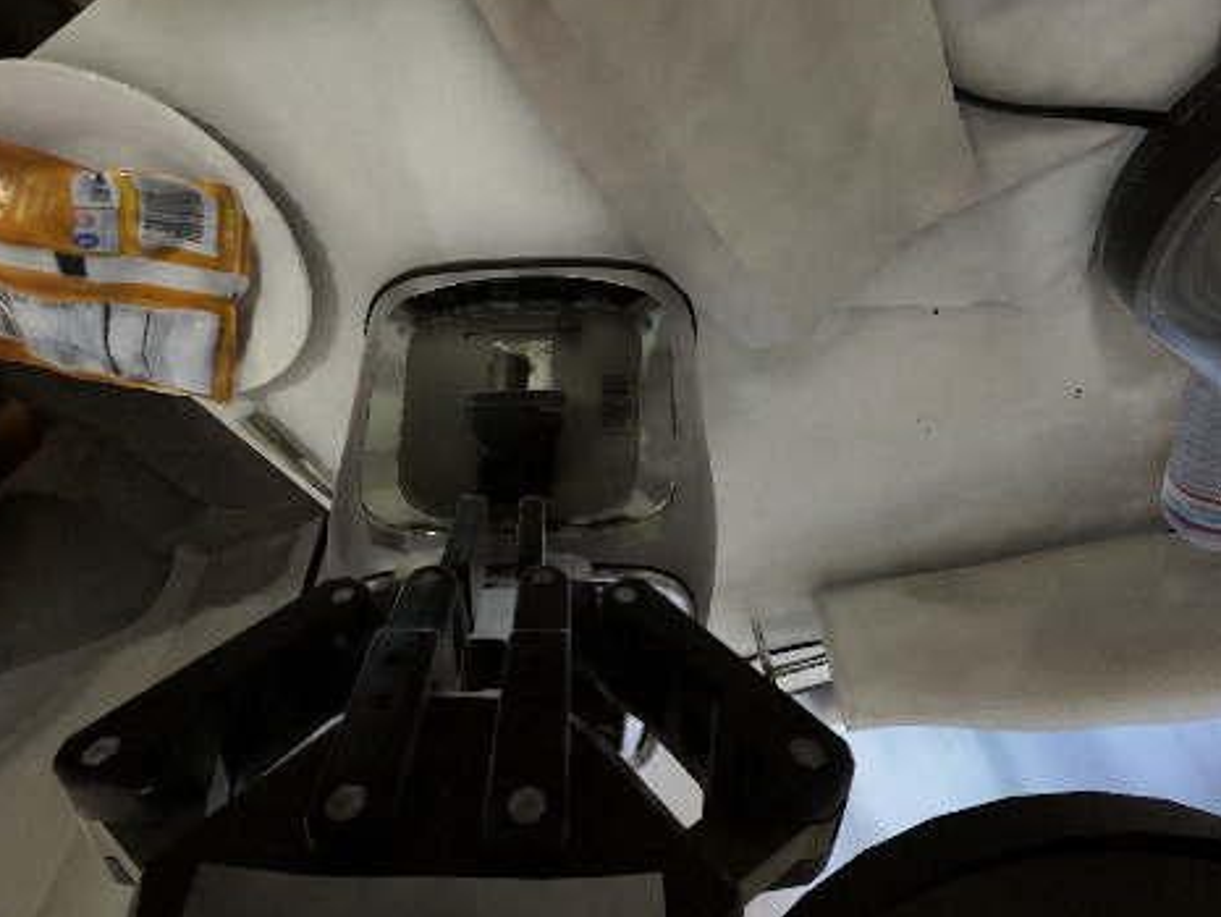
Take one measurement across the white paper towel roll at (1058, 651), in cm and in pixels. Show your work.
Real size ≈ 13.5 cm
Edge pixels: (1046, 550), (1068, 730)
Apparent size = sqrt((1068 - 1046)^2 + (730 - 550)^2) = 181 px
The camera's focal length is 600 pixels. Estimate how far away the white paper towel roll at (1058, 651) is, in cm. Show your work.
Distance = focal length * real size / apparent size = 600 * 13.5 / 181 = 44.8 cm
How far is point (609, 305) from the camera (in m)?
0.29
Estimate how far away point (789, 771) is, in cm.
9.4
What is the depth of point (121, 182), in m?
0.26
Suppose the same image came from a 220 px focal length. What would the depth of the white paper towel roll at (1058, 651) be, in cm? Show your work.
Distance = focal length * real size / apparent size = 220 * 13.5 / 181 = 16.4 cm
